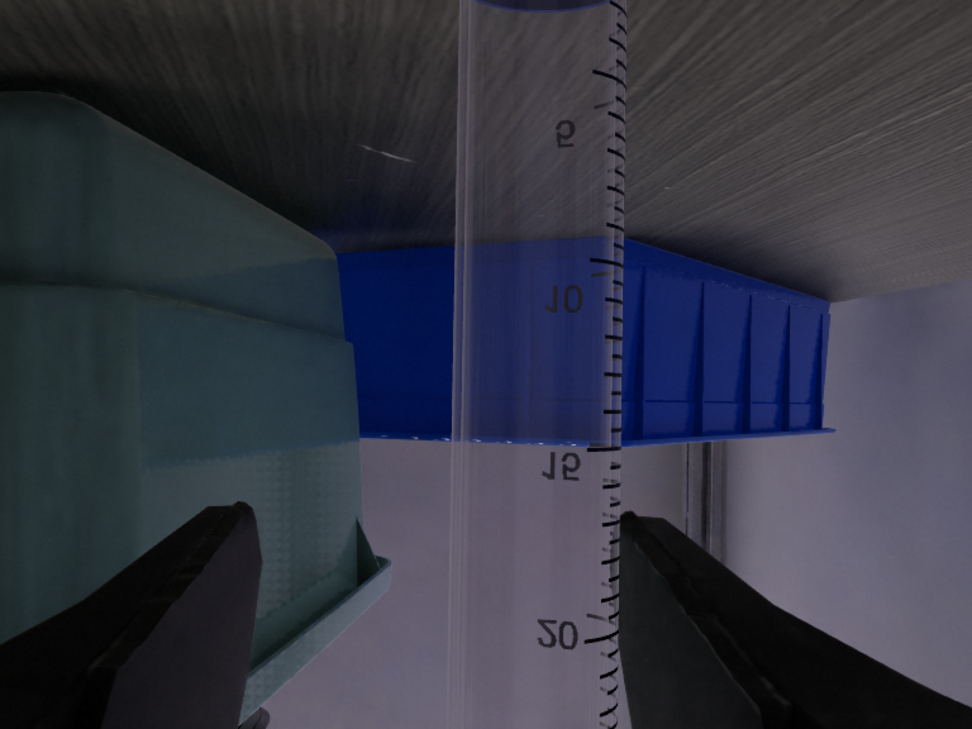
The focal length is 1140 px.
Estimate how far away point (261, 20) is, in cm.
20.5
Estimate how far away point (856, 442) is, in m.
0.808
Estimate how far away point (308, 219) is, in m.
0.436
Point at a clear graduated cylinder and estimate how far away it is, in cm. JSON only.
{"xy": [552, 57], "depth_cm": 12.5}
